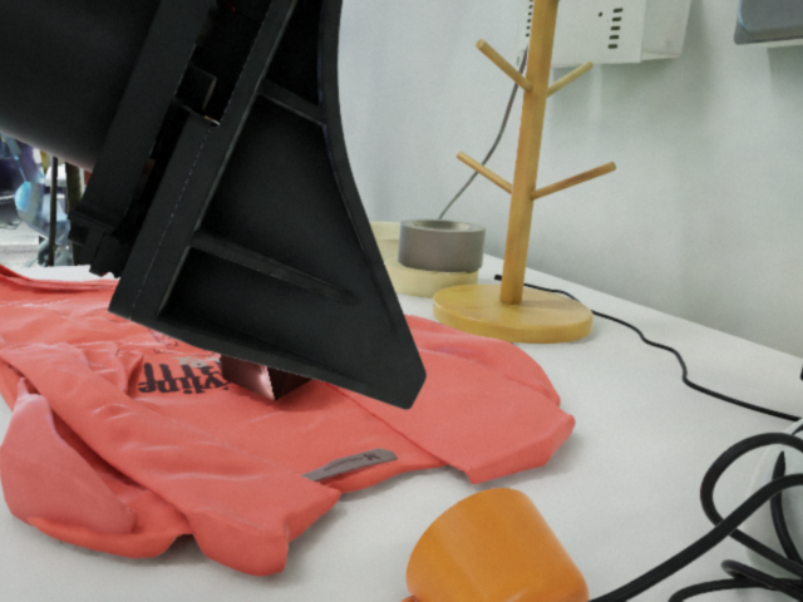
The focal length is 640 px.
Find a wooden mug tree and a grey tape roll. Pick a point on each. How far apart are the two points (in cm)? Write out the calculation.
Wooden mug tree: pixel (508, 302), depth ≈ 65.2 cm
Grey tape roll: pixel (417, 242), depth ≈ 74.0 cm
Offset across the image ≈ 10.9 cm
Depth offset = 74.0 - 65.2 = 8.8 cm
Distance = √(offset across the image² + depth offset²) = √(10.9² + 8.8²) = 14.0 cm
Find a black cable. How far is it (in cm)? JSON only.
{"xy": [774, 413], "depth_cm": 45.7}
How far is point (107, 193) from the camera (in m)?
0.153
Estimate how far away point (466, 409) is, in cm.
40.8
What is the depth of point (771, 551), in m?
0.228
